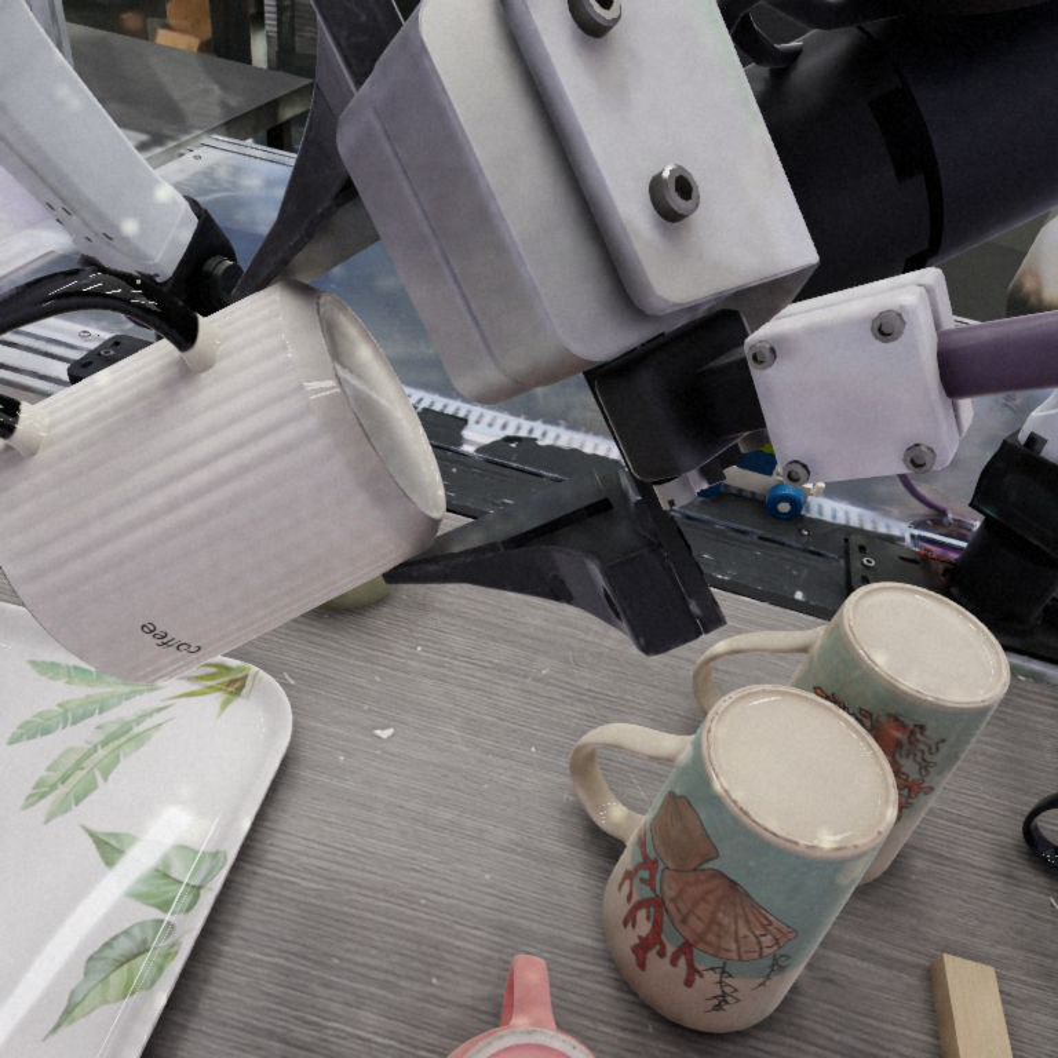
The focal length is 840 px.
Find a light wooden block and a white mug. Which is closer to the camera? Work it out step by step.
Light wooden block: pixel (977, 1025), depth: about 37.2 cm
White mug: pixel (298, 509), depth: about 20.6 cm
Depths: 20.6 < 37.2
Closer: white mug
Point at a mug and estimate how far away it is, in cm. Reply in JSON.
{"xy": [776, 779], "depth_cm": 30.9}
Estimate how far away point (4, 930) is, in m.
0.349
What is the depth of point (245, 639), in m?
0.245
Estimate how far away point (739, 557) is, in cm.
61.2
